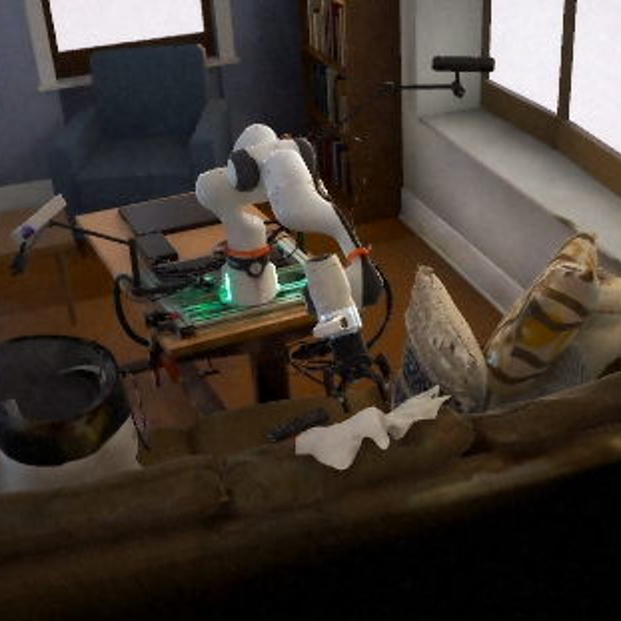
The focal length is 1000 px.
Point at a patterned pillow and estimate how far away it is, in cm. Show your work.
Position in the image: (530, 342)
Opposite edges: (521, 294), (573, 337)
Size in pixels = √((573 - 521)² + (337 - 294)²) = 67 px
Real size ≈ 17.2 cm
Distance from the camera = focal length × real size / size in pixels = 1000 × 17.2 / 67 = 256.7 cm
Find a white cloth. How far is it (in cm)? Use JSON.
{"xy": [368, 422], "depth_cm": 201.7}
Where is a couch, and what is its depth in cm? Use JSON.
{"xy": [58, 526], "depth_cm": 188.9}
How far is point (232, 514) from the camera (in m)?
1.973
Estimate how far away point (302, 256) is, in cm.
314.1
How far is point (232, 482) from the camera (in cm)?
199.9
